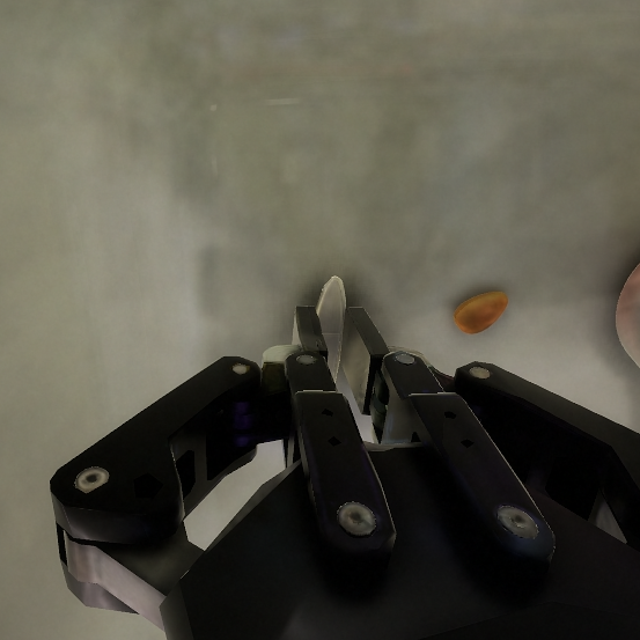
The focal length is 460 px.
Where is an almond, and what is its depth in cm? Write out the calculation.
Position in the image: (472, 323)
Opposite edges: (457, 326), (506, 296)
Size in pixels = sqrt((506 - 457)^2 + (326 - 296)^2) = 57 px
Physical size ≈ 2.0 cm
Depth = focal length * physical size / size in pixels = 460 * 2.0 / 57 = 16.1 cm
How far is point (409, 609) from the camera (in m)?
0.066
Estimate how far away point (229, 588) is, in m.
0.068
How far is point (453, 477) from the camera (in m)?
0.082
